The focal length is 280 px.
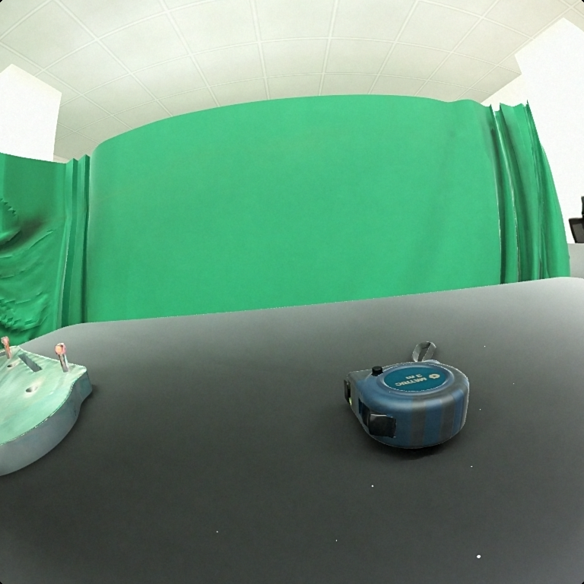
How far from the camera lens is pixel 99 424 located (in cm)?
15.7

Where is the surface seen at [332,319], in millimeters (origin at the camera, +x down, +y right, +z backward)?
(40, 58, -404)

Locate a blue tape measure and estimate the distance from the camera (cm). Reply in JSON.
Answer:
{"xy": [395, 407], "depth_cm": 11.4}

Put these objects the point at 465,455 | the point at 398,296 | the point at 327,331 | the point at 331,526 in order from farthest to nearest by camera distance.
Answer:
the point at 398,296
the point at 327,331
the point at 465,455
the point at 331,526

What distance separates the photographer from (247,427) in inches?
6.37

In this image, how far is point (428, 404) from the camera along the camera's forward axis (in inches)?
4.28

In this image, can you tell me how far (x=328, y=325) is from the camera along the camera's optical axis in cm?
37.8

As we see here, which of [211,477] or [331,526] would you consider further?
[211,477]

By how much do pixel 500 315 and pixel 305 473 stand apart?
34.0 centimetres

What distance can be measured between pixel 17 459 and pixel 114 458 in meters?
0.070

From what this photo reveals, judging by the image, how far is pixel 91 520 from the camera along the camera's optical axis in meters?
0.075

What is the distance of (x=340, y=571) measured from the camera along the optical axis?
0.062m

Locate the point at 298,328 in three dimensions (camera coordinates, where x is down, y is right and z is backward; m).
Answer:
(0.049, 0.009, -0.379)

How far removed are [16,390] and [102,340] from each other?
25.0cm

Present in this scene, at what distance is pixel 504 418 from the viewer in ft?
0.406

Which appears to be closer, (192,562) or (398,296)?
(192,562)

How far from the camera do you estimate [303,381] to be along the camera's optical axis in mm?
221

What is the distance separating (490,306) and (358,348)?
0.840 ft
